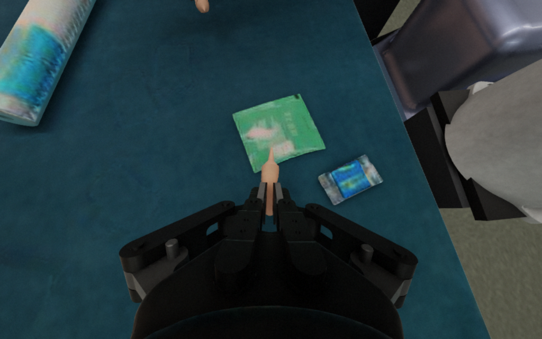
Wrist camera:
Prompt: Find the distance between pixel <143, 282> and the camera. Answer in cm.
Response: 6.3

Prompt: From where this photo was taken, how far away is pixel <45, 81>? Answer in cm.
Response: 21.2

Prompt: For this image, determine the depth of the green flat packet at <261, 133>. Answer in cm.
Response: 21.4

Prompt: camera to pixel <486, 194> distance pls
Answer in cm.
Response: 19.4

